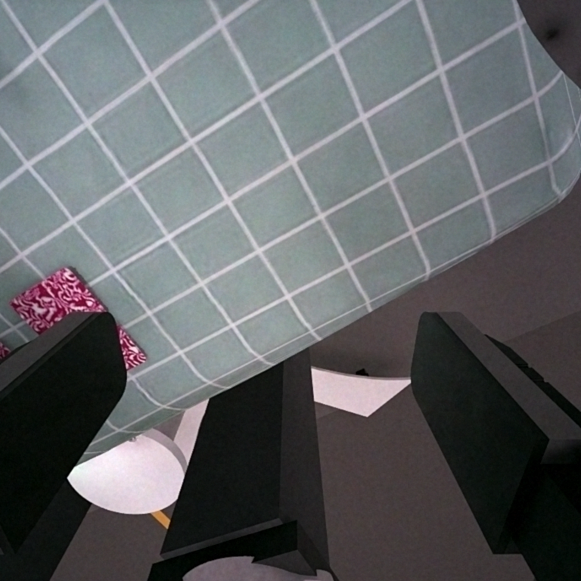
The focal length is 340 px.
Q: I want to know how far the surface at column 107, row 242 is from the camera. Give it in millimeters. Just the number.
A: 226
Q: Camera-to-surface at column 254, row 393 range? Give it in millimeters. Just the number.
A: 538
Q: Please tell me the depth of the surface at column 241, row 513 as seen from the camera. Give it in millimeters. Just the number.
A: 361
Q: Measure how far the surface at column 47, row 90 and the surface at column 503, row 517 are from each other. Give it in millimeters. Just the number.
A: 263
Q: depth of the surface at column 503, row 517
Give it in millimeters. Just the number.
A: 47
